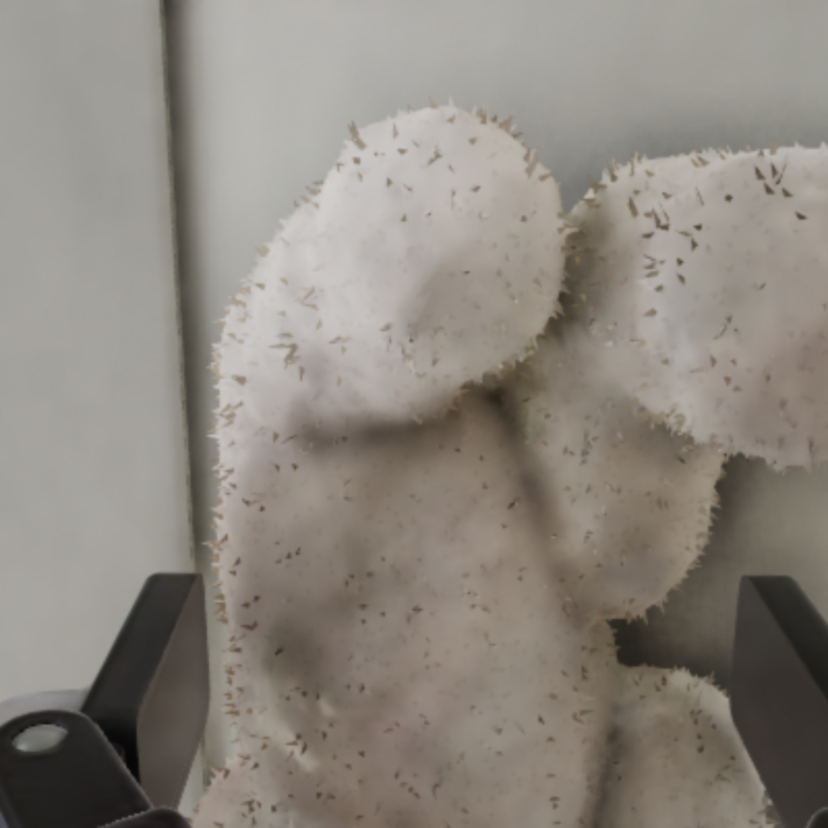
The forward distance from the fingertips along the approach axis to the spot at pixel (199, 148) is 2.1in.
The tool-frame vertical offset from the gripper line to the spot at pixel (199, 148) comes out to 2.4in up.
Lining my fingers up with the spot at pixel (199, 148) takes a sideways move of 1.8in to the left.
